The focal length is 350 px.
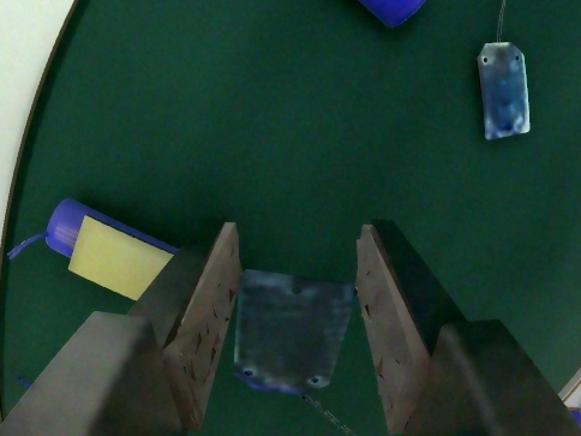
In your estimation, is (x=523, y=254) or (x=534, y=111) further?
(x=523, y=254)

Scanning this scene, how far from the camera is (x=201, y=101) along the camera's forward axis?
0.106 meters

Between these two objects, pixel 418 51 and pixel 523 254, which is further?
pixel 523 254

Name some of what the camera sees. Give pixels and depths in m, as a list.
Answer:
- dark teal board (275, 350): 0.078 m
- blue battery (389, 3): 0.086 m
- yellow rectangular plate (132, 274): 0.099 m

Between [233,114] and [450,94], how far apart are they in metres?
0.077

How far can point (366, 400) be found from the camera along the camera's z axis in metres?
0.163

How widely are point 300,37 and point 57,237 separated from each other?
100 mm

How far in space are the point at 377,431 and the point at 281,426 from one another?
0.192 ft

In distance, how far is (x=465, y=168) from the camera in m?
0.124

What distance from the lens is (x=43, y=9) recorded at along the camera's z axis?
8.1 cm

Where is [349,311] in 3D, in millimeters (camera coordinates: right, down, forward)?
(13, 20, 73)

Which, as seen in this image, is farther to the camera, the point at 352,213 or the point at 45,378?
the point at 352,213

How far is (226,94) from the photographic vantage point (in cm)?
10.6

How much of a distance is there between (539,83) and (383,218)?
9.1 centimetres

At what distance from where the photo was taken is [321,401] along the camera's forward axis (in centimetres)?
15.9

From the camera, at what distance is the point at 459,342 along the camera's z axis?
0.096ft

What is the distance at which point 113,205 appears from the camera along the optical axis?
114 millimetres

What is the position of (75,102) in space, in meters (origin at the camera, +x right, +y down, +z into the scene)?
(-0.073, -0.039, 0.100)
